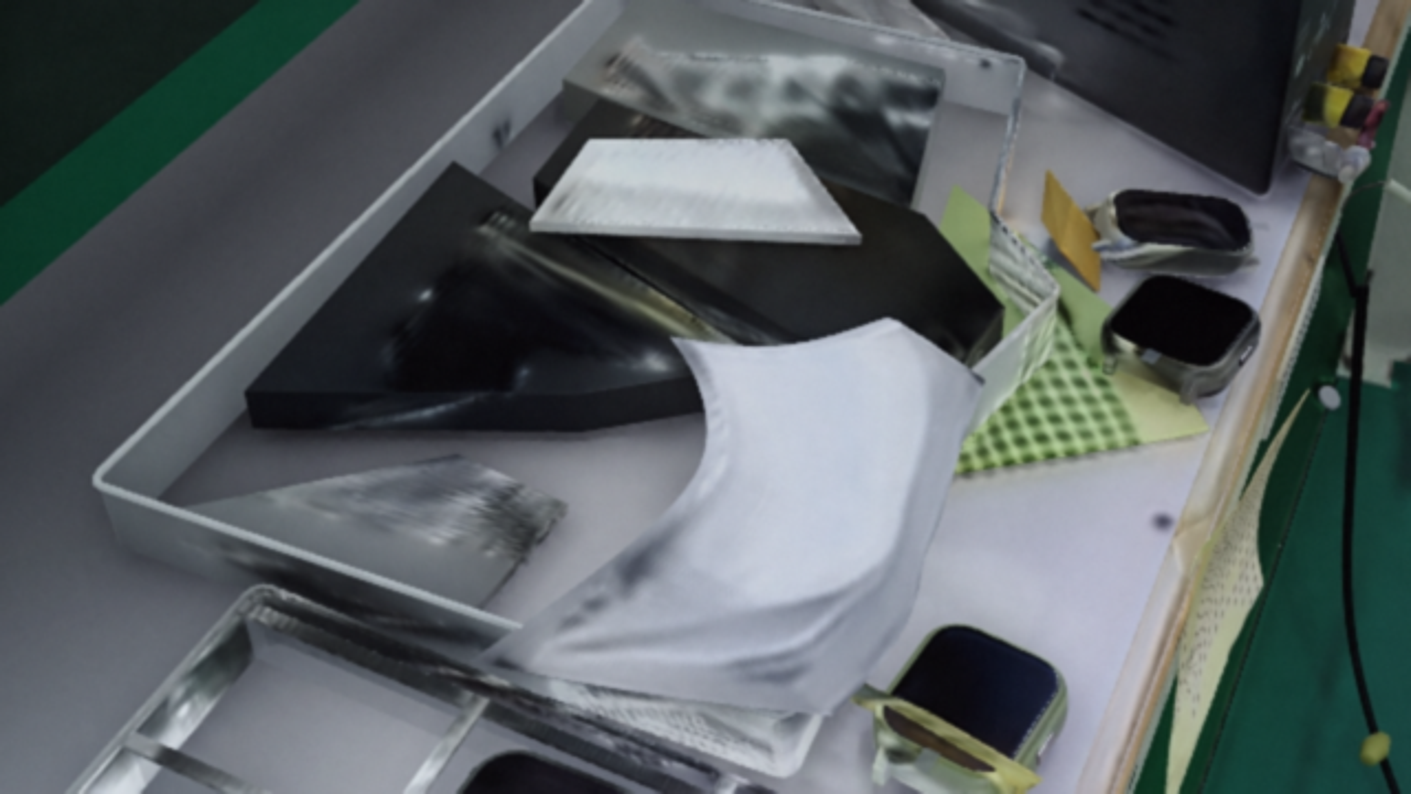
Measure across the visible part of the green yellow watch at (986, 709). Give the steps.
True size: about 5.3 cm
Endpoints: (866, 709), (1069, 709)
Size in pixels = 1069 - 866 = 203 px
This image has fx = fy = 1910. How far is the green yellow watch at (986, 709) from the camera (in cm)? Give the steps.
Distance = focal length * true size / size in pixels = 1910 * 5.3 / 203 = 49.9 cm
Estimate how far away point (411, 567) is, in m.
0.558
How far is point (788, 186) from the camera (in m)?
0.648
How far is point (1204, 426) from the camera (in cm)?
60.4
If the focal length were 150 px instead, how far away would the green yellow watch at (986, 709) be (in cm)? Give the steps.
Distance = focal length * true size / size in pixels = 150 * 5.3 / 203 = 3.9 cm
